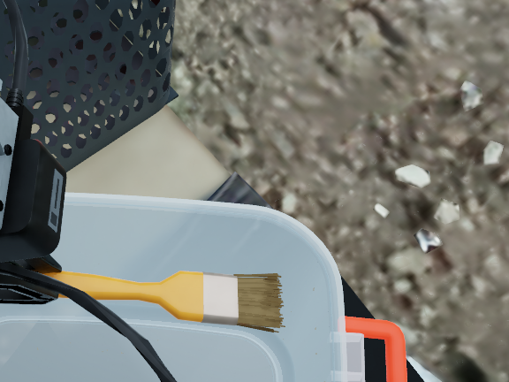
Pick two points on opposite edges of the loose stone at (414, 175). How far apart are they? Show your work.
Actual size ≈ 7.2 cm
Opposite edges: (396, 169), (431, 181)
Apparent size = sqrt((431 - 396)^2 + (181 - 169)^2) = 37 px
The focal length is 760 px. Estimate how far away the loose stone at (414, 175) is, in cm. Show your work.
Depth = focal length * actual size / apparent size = 760 * 7.2 / 37 = 147.9 cm
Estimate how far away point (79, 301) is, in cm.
33.2
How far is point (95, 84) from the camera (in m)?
0.650
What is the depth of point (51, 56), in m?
0.802
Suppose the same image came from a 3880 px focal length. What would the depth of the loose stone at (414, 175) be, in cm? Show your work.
Depth = focal length * actual size / apparent size = 3880 * 7.2 / 37 = 755.0 cm
